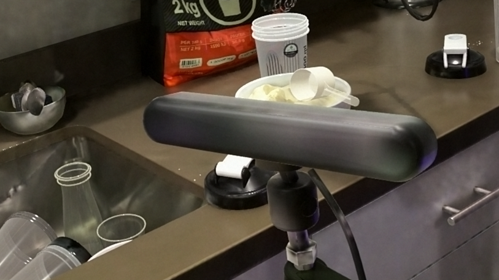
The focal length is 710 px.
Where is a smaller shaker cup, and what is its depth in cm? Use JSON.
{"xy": [288, 57], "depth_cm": 113.6}
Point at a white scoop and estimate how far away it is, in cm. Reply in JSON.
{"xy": [313, 83], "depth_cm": 103.3}
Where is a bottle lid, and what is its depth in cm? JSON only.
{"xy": [469, 60], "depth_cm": 117.0}
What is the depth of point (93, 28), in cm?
137.6
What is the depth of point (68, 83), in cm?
134.7
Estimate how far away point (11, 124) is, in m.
1.17
